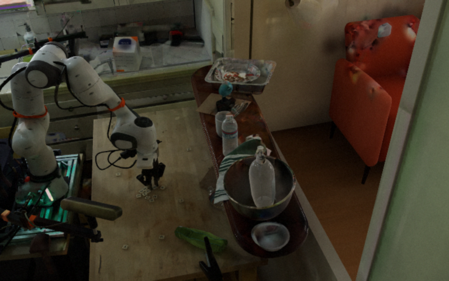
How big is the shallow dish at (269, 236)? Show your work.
True size: about 12.6 cm
Endpoints: (252, 236), (289, 236)
Size in pixels = 289 - 252 = 37 px
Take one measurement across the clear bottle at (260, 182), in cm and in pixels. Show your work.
True size: about 8.8 cm
Endpoints: (250, 183), (275, 182)
Size in pixels = sqrt((275 - 250)^2 + (183 - 182)^2) = 25 px
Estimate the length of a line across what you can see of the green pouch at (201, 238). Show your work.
True size: about 20.4 cm
Endpoints: (175, 230), (225, 247)
Size in pixels = sqrt((225 - 175)^2 + (247 - 230)^2) = 53 px
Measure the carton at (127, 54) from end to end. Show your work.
True size: about 22.5 cm
Endpoints: (126, 36), (128, 71)
Size in pixels = sqrt((128 - 126)^2 + (71 - 36)^2) = 35 px
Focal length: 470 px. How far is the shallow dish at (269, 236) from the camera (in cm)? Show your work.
Distance = focal length * true size / size in pixels = 470 * 12.6 / 37 = 160.1 cm
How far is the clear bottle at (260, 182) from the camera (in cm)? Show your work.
Distance = focal length * true size / size in pixels = 470 * 8.8 / 25 = 165.4 cm
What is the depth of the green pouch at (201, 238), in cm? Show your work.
Distance = focal length * true size / size in pixels = 470 * 20.4 / 53 = 180.9 cm
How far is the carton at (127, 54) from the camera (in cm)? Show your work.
Distance = focal length * true size / size in pixels = 470 * 22.5 / 35 = 302.1 cm
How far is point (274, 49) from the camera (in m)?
3.427
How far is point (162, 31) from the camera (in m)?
3.209
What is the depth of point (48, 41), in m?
2.236
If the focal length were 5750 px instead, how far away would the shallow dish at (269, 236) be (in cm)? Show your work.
Distance = focal length * true size / size in pixels = 5750 * 12.6 / 37 = 1958.1 cm
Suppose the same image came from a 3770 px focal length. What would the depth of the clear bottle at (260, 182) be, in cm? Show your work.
Distance = focal length * true size / size in pixels = 3770 * 8.8 / 25 = 1327.0 cm
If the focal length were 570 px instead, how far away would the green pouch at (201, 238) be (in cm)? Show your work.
Distance = focal length * true size / size in pixels = 570 * 20.4 / 53 = 219.4 cm
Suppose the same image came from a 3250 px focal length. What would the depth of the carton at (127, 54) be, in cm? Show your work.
Distance = focal length * true size / size in pixels = 3250 * 22.5 / 35 = 2089.3 cm
